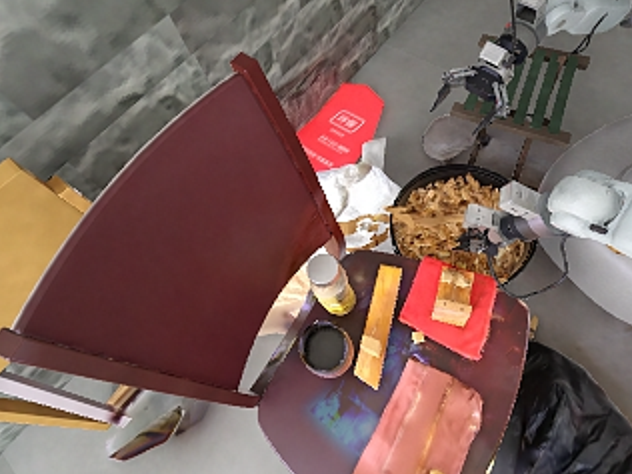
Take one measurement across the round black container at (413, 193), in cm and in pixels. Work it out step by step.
Physical size ≈ 12.3 cm
Edge pixels: (447, 164), (453, 213)
Apparent size = √((453 - 447)² + (213 - 164)²) = 49 px
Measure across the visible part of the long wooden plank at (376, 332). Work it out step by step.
Physical size ≈ 22.6 cm
Edge pixels: (365, 381), (392, 266)
Apparent size = √((392 - 365)² + (381 - 266)²) = 118 px
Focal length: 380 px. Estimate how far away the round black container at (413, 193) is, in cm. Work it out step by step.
Distance = focal length · physical size / apparent size = 380 · 12.3 / 49 = 95.4 cm
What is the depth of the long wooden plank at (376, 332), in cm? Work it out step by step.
Distance = focal length · physical size / apparent size = 380 · 22.6 / 118 = 72.8 cm
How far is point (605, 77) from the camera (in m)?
1.501
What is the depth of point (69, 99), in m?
0.819
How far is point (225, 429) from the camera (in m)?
1.090
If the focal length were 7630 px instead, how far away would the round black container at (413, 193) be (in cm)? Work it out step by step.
Distance = focal length · physical size / apparent size = 7630 · 12.3 / 49 = 1915.3 cm
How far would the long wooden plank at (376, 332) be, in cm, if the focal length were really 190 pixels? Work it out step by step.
Distance = focal length · physical size / apparent size = 190 · 22.6 / 118 = 36.4 cm
